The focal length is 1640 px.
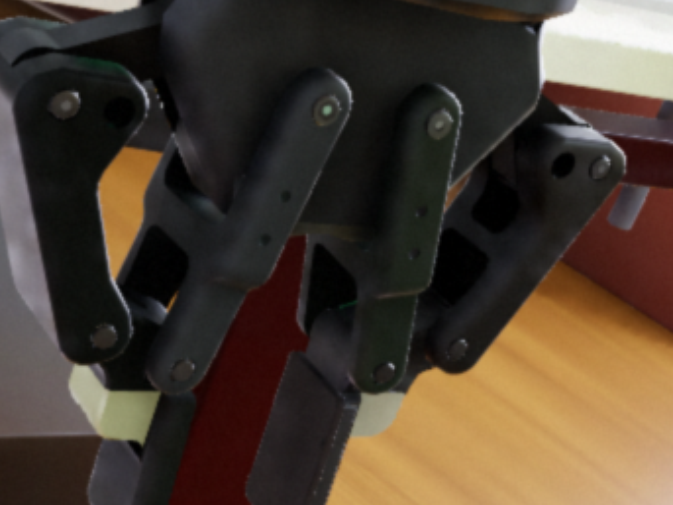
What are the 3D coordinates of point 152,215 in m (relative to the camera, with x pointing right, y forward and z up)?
(-0.036, 0.319, 0.007)

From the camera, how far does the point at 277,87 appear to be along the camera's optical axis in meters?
0.294

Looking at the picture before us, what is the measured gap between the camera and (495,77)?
317mm

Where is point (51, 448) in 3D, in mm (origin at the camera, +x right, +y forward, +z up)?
(-219, 1264, -151)

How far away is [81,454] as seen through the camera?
1283 millimetres

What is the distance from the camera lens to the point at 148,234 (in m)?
0.320

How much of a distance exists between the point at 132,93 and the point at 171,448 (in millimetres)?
78

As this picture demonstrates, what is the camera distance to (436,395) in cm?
205.3

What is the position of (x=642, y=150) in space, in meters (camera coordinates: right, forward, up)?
(0.171, 0.916, 0.057)

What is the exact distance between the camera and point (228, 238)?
0.980 ft

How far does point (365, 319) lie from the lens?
0.326 meters

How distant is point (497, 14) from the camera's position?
279 mm

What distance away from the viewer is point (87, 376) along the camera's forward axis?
31.7 centimetres
